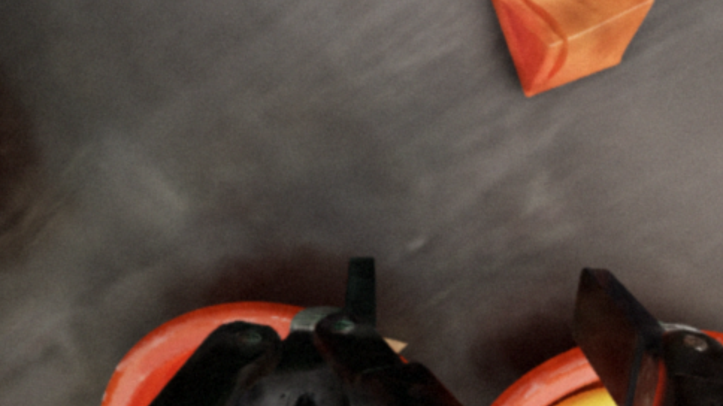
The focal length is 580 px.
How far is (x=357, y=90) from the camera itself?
0.868 feet

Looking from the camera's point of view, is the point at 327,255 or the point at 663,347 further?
the point at 327,255

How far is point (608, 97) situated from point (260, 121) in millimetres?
159

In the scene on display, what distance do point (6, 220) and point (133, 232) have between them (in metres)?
0.07

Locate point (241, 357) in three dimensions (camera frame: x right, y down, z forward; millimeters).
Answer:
(-22, 28, 105)

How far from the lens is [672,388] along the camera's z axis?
0.10 metres

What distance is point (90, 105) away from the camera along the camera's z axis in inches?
10.89

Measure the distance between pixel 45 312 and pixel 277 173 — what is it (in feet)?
0.53

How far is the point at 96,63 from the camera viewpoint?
10.59 inches

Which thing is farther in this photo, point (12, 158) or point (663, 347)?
point (12, 158)

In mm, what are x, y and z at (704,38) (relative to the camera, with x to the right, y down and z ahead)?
(145, -70, 246)

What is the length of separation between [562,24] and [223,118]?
15.5cm

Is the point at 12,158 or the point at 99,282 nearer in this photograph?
the point at 12,158

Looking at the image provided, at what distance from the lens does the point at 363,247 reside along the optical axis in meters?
0.29

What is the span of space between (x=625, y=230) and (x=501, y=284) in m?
0.06

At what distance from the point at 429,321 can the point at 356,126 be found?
0.11 meters

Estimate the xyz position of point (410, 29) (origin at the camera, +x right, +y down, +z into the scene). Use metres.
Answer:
(0.021, -0.076, 0.253)

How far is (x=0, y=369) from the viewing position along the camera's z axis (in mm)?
339

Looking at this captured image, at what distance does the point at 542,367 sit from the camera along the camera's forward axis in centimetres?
25.4

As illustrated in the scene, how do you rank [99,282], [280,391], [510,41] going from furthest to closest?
1. [99,282]
2. [510,41]
3. [280,391]

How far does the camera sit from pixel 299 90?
26.7 centimetres

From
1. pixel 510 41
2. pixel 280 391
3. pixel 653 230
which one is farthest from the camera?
pixel 653 230

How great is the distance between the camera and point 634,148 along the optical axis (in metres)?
0.27
